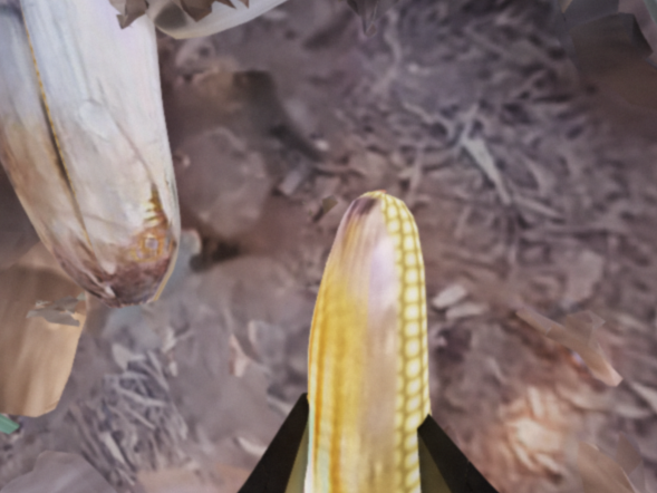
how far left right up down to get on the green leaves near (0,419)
10 in to the left and 3 in down
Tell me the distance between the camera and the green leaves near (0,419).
8 in
